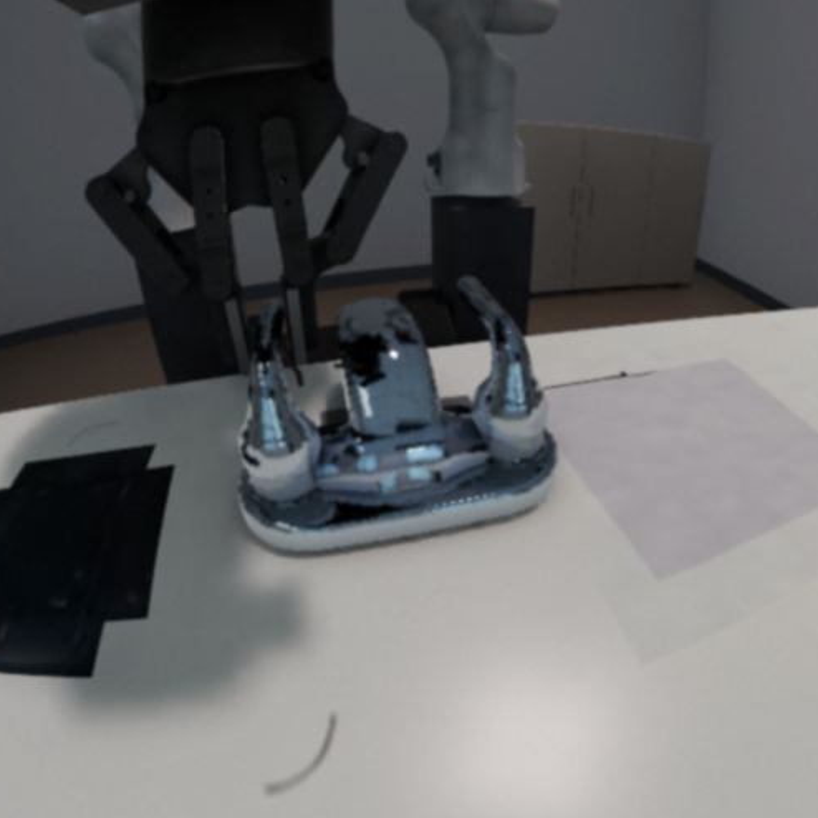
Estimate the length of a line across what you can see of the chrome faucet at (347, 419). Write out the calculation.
Actual span ≈ 12.0 cm
Edges: (240, 431), (546, 397)
Span in the image = √((546 - 240)² + (431 - 397)²) = 308 px
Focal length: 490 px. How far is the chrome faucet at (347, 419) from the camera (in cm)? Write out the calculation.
Distance = focal length × actual span / span in the image = 490 × 12.0 / 308 = 19.1 cm
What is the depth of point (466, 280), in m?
0.237
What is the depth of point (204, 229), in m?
0.161
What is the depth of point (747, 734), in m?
0.109
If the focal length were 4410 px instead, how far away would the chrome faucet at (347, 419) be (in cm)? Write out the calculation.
Distance = focal length × actual span / span in the image = 4410 × 12.0 / 308 = 171.8 cm
